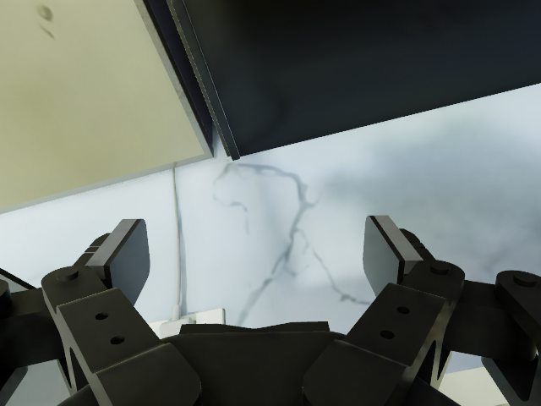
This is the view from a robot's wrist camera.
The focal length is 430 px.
(1) Estimate the real-world distance between the spot at pixel (489, 359) and the spot at pixel (160, 131). A rough figure will do.
Solution: Around 79 cm.
(2) Which one is more in the foreground, the spot at pixel (489, 359) or the spot at pixel (160, 131)?
Solution: The spot at pixel (489, 359).
(3) Which is further off, the spot at pixel (334, 51) or the spot at pixel (496, 243)?
Solution: The spot at pixel (334, 51).
(4) ok so the spot at pixel (71, 109) and the spot at pixel (360, 393), which one is further away from the camera in this shot
Solution: The spot at pixel (71, 109).
(5) The spot at pixel (360, 393) to the spot at pixel (496, 243), how far? A rough figure will do.
Solution: Around 64 cm.
(6) Along the viewing direction, how far away is the spot at pixel (262, 370)? A rough figure will do.
Solution: Around 8 cm.
